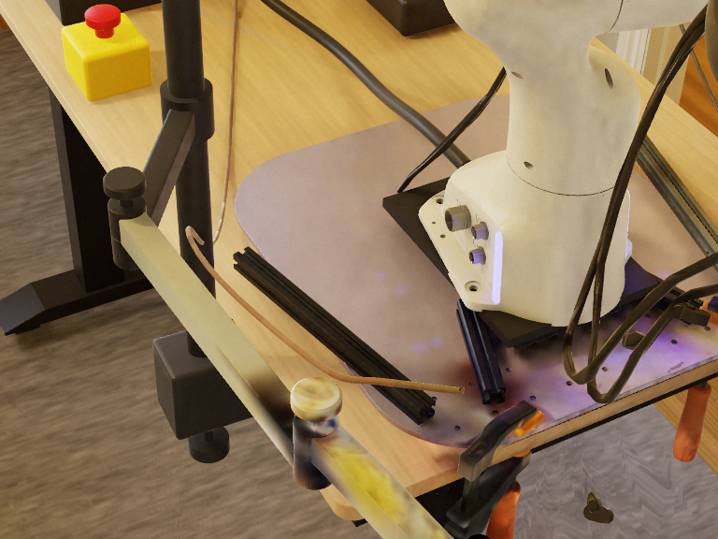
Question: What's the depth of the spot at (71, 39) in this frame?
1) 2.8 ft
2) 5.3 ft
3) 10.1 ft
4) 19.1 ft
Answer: 2) 5.3 ft

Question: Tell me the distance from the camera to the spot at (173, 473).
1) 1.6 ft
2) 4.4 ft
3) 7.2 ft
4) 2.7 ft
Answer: 3) 7.2 ft

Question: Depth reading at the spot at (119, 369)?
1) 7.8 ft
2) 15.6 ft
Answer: 1) 7.8 ft

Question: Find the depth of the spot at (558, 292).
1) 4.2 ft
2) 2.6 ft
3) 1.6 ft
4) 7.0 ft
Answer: 1) 4.2 ft

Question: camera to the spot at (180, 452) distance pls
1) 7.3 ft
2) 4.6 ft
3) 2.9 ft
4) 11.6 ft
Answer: 1) 7.3 ft

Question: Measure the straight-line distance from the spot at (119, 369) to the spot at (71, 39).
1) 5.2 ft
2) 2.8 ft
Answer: 2) 2.8 ft

